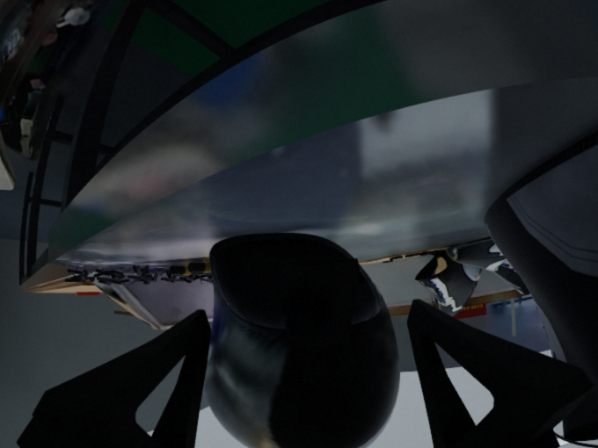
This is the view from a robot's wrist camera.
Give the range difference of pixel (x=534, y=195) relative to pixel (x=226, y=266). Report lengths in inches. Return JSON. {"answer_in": -2.0}
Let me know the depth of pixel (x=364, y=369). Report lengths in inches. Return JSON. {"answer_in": 2.8}
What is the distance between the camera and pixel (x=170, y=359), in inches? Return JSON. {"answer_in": 2.9}
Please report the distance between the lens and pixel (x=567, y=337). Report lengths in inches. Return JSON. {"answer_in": 2.4}
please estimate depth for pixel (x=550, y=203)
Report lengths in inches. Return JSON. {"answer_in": 2.4}
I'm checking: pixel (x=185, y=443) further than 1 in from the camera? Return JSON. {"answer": true}
